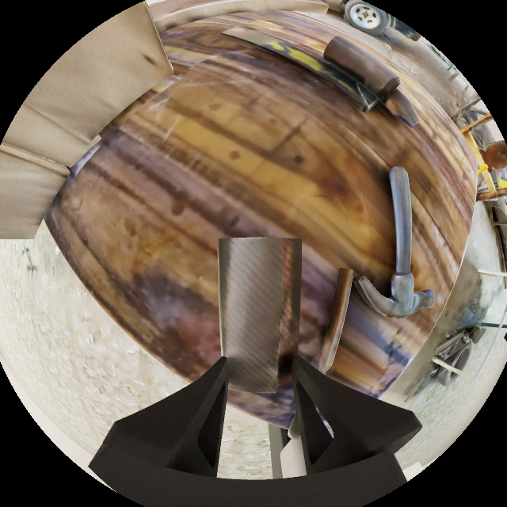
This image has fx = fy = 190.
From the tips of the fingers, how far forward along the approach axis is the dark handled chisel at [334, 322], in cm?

7.3 cm

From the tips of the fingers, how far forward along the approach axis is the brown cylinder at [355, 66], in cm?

9.6 cm

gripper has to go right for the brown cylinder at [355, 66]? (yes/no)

Yes

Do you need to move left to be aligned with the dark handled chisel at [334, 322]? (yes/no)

No

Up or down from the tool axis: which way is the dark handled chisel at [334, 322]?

Down

